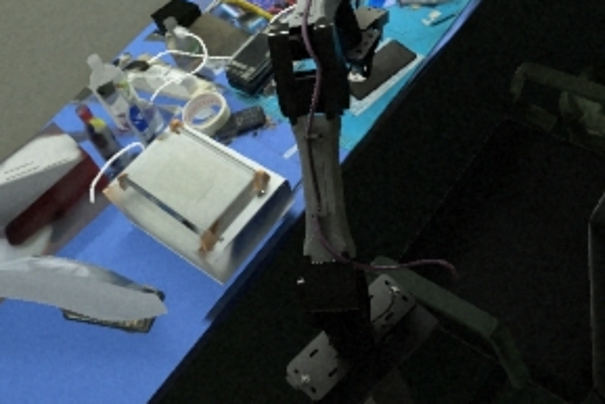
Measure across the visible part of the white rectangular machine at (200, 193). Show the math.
Real size ≈ 19.2 cm
Edges: (165, 245), (231, 148)
Apparent size = √((231 − 165)² + (245 − 148)²) = 117 px
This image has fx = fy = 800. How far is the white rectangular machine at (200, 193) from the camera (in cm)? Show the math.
Depth = focal length × real size / apparent size = 800 × 19.2 / 117 = 131.3 cm
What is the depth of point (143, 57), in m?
1.687
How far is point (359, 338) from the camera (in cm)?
107.9
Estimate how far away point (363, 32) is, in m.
1.394
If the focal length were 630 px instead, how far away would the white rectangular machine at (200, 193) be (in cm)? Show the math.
Depth = focal length × real size / apparent size = 630 × 19.2 / 117 = 103.4 cm
